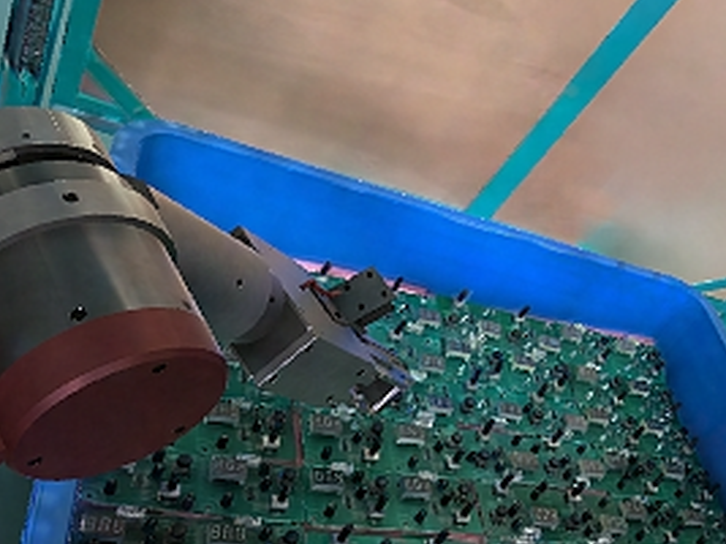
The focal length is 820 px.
In camera coordinates, the circuit panel seen at (615, 395) has a depth of 81 cm.
In camera coordinates, the surface at (599, 534) has a depth of 65 cm.
In camera coordinates, the surface at (80, 322) has a depth of 25 cm.
In camera coordinates, the surface at (153, 31) has a depth of 73 cm.
In camera coordinates, the surface at (417, 85) has a depth of 77 cm.
In camera coordinates, the surface at (618, 273) has a depth of 82 cm.
The segment joining the surface at (417, 85) and the circuit panel seen at (615, 395) has a length of 37 cm.
When the surface at (694, 398) and the surface at (213, 499) are compared by distance to the camera, the closer is the surface at (213, 499).
